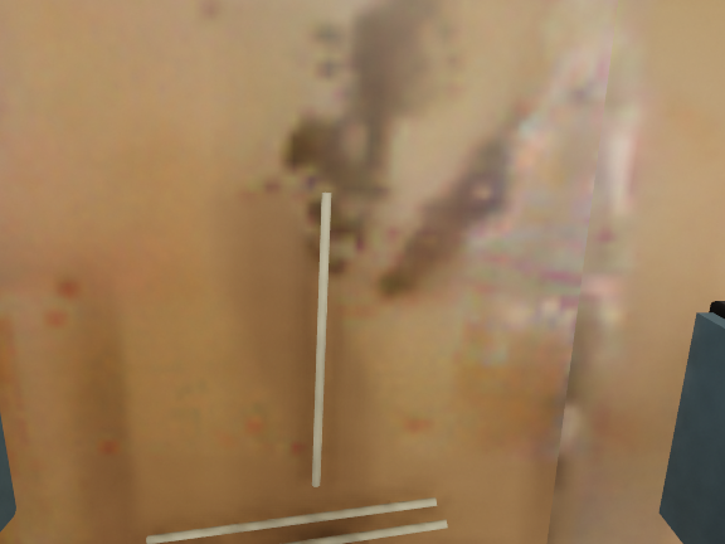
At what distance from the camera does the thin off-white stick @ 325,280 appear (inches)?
Somewhere near 4.2in.
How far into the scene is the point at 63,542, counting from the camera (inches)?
4.9in, roughly.
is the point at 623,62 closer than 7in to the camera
Yes.
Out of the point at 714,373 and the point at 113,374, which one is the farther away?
The point at 113,374 is farther.
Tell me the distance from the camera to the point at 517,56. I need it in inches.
It's 3.9in away.
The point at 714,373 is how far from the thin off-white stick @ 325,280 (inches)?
Roughly 2.6in in a straight line.
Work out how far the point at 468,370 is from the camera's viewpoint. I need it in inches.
Roughly 4.5in.
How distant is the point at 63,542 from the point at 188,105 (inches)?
Around 3.9in, point to point.
